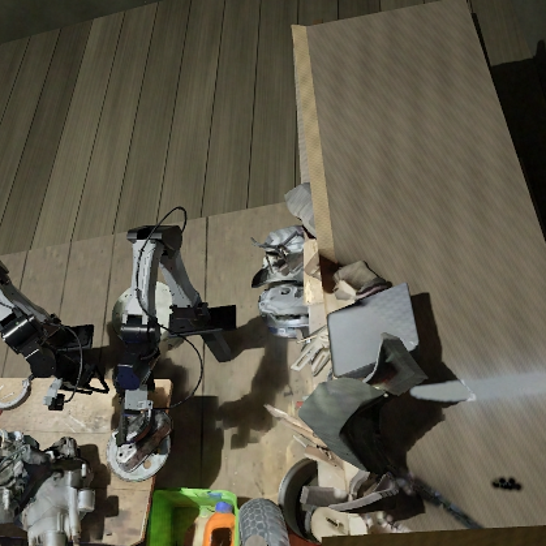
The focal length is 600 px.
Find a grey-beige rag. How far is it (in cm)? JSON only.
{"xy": [362, 274], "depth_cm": 133.0}
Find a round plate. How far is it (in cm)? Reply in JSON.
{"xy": [159, 461], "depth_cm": 162.5}
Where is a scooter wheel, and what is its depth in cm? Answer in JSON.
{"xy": [262, 541], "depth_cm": 79.9}
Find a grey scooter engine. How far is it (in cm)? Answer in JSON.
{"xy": [25, 486], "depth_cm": 145.9}
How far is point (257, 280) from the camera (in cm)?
184.0
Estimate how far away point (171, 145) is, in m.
2.61
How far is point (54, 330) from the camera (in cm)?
177.5
